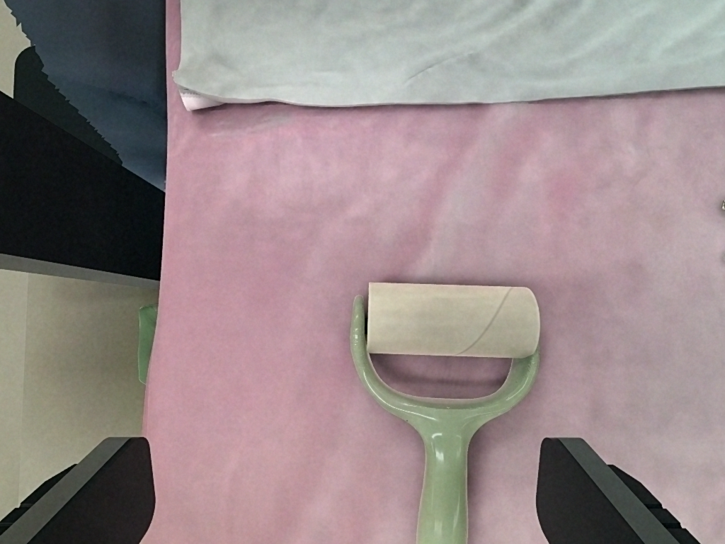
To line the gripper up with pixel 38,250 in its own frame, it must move 1.0 centimetres up.
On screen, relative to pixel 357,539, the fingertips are higher.
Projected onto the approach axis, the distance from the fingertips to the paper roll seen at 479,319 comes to 13.1 centimetres.
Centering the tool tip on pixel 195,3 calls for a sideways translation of 12.1 centimetres left.
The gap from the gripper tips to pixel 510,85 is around 28.5 centimetres.
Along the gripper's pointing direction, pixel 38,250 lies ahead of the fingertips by 29.8 centimetres.
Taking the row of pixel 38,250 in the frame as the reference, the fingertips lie below it.
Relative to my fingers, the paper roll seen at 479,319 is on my right.
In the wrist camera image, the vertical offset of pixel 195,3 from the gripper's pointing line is 20.2 centimetres up.
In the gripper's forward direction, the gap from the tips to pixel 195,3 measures 23.8 centimetres.
